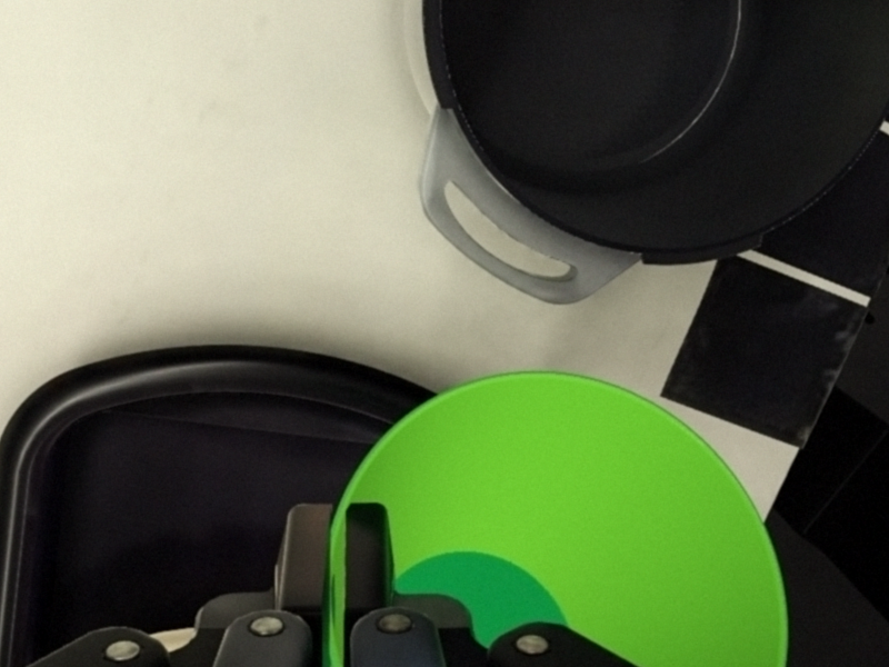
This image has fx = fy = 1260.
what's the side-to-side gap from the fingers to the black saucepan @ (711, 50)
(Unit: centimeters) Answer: Right: 10.4 cm
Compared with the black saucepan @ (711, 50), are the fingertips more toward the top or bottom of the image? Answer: Bottom
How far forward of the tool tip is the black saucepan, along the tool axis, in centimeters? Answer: Around 17.9 cm
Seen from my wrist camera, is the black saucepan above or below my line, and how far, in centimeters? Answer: Up: 7.0 cm
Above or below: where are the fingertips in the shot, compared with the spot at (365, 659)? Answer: Above
